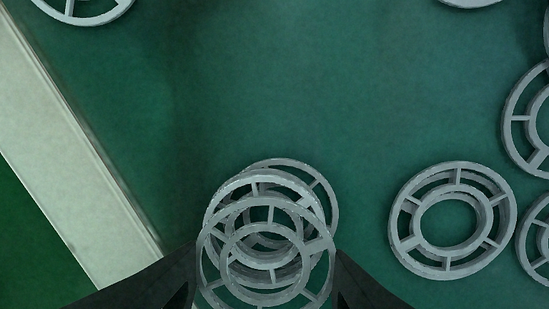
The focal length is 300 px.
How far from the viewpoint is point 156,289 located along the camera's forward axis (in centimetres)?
7.6

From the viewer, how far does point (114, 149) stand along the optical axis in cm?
13.5

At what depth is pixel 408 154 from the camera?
13.2cm

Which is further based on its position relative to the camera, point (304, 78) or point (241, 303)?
point (241, 303)

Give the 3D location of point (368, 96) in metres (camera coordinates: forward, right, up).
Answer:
(0.127, 0.039, 0.024)

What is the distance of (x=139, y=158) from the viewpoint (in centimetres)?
13.6

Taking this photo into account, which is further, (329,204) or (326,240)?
(329,204)

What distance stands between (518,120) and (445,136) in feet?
0.099

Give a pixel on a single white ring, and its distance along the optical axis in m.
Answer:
(120, 9), 0.118 m

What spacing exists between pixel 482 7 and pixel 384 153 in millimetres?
67

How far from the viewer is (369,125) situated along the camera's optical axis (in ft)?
0.424

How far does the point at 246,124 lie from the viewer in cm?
13.1

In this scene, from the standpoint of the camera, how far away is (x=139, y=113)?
13.1cm

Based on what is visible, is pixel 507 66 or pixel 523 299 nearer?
pixel 507 66

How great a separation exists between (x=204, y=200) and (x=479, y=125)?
0.124 metres

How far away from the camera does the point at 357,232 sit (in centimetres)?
14.1

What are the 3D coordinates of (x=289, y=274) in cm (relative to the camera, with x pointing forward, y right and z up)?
(13.6, 0.7, -5.4)

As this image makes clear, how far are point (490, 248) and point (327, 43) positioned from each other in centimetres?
11.4
